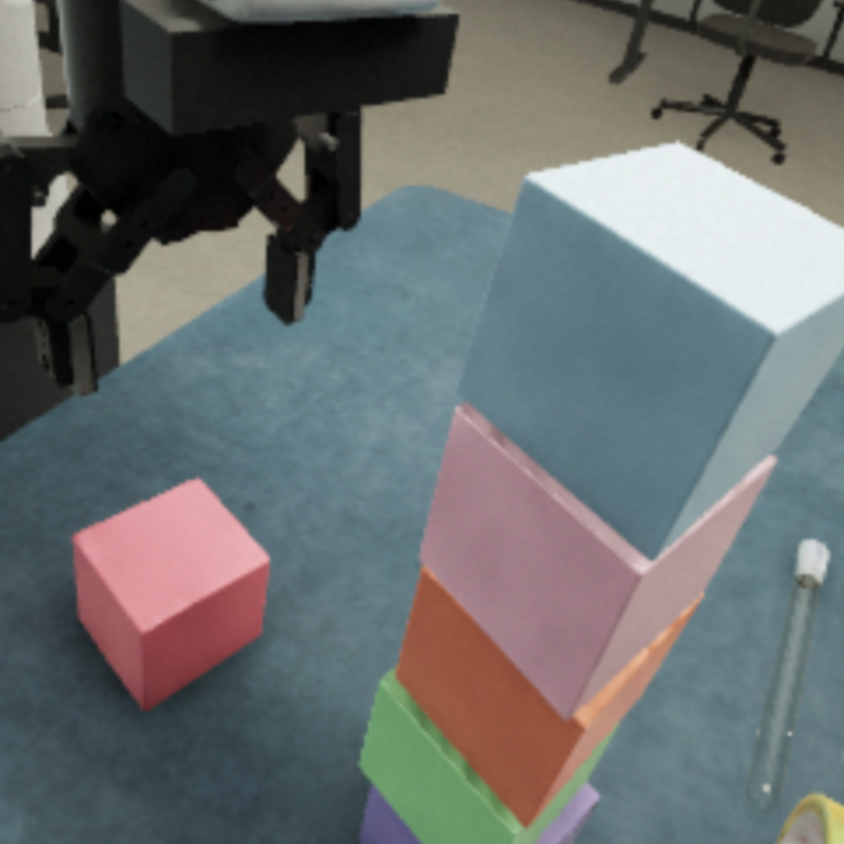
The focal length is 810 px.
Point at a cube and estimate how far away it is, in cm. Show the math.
Position in the image: (169, 555)
Opposite edges: (91, 636), (247, 532)
Size in the image = √((247 - 91)² + (636 - 532)²) = 187 px
Physical size ≈ 10.0 cm
Distance = focal length × physical size / size in the image = 810 × 10.0 / 187 = 43.3 cm
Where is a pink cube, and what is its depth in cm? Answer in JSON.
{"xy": [562, 628], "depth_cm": 21.9}
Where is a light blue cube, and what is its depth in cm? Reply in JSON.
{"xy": [656, 411], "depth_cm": 18.1}
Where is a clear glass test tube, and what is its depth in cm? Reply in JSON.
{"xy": [772, 747], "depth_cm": 43.9}
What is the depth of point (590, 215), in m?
0.180
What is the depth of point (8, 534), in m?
0.481
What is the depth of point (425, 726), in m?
0.290
